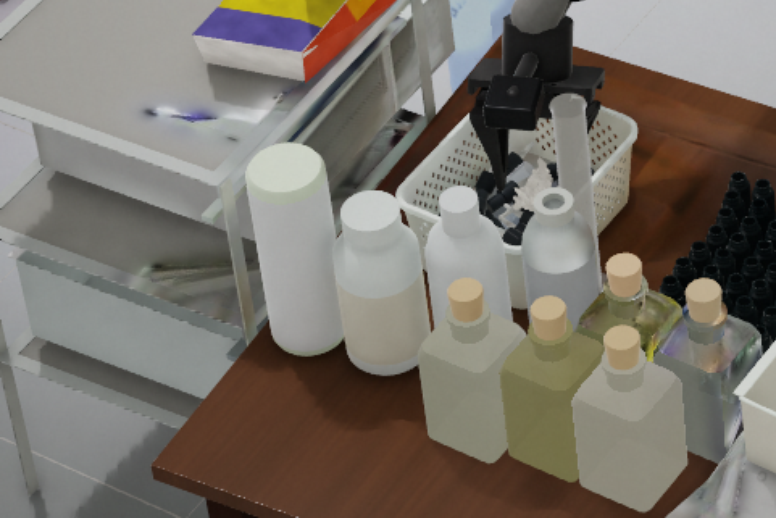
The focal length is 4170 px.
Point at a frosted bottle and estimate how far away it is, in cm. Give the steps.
Location: (615, 451)
Opposite edges: (572, 422), (683, 414)
Span in the image = sqrt((683 - 572)^2 + (422 - 414)^2) = 111 px
True span: about 8.6 cm
Depth = focal length * true span / span in the image = 4170 * 8.6 / 111 = 323.1 cm
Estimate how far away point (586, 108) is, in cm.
336.0
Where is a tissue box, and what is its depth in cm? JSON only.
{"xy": [275, 21], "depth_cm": 333.3}
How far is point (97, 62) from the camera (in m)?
3.385
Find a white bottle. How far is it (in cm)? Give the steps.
Location: (396, 309)
Opposite edges: (340, 306), (425, 295)
Span in the image = sqrt((425 - 340)^2 + (306 - 295)^2) = 86 px
True span: about 6.7 cm
Depth = focal length * true span / span in the image = 4170 * 6.7 / 86 = 324.9 cm
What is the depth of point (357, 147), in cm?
350.0
